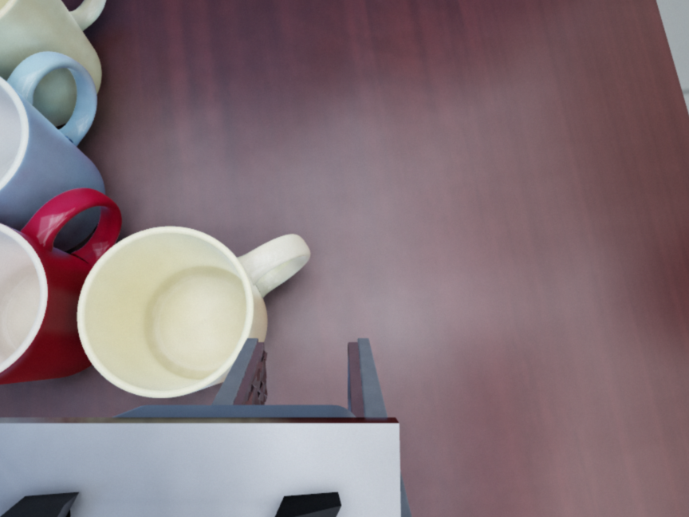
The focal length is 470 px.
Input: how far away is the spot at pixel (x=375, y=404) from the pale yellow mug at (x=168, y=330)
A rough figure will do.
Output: 23 cm
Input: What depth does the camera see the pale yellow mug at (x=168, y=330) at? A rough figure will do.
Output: 30 cm
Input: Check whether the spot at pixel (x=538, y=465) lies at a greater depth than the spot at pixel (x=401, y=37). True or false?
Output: False
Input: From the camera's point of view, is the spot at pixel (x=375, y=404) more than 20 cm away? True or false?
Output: False
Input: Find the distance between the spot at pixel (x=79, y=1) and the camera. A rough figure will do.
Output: 35 cm
